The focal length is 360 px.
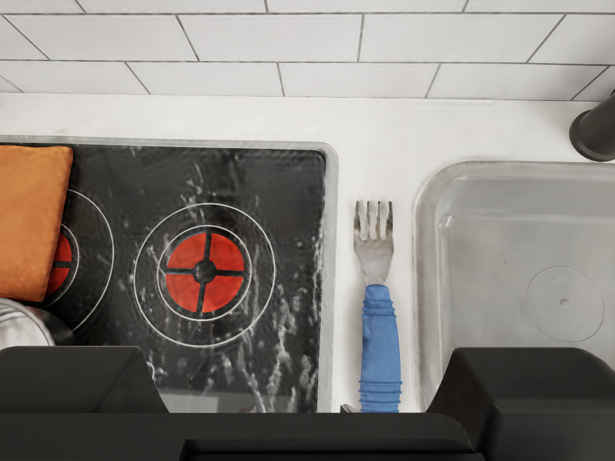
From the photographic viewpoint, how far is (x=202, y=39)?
0.211m

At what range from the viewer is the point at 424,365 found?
211 mm

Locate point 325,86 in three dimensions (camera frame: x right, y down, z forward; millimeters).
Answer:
(12, -98, 248)

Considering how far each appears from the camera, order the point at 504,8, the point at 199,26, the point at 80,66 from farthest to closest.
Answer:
1. the point at 80,66
2. the point at 199,26
3. the point at 504,8

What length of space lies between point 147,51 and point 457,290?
0.275 meters

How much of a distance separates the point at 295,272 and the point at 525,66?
18.8 cm

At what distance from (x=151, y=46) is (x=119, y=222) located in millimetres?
113

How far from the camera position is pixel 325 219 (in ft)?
0.769

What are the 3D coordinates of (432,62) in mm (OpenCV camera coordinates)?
(76, -102, 219)

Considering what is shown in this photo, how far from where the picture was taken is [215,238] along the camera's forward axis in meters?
0.235

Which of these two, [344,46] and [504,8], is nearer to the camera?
[504,8]

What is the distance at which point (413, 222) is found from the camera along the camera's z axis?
0.234 metres

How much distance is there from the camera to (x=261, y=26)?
0.199 metres

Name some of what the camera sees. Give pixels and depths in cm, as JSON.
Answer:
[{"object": "blue handled fork", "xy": [378, 340], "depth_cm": 20.3}]

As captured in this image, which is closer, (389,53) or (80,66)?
(389,53)

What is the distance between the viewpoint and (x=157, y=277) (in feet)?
0.759

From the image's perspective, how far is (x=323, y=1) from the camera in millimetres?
181

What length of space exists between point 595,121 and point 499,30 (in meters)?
0.089
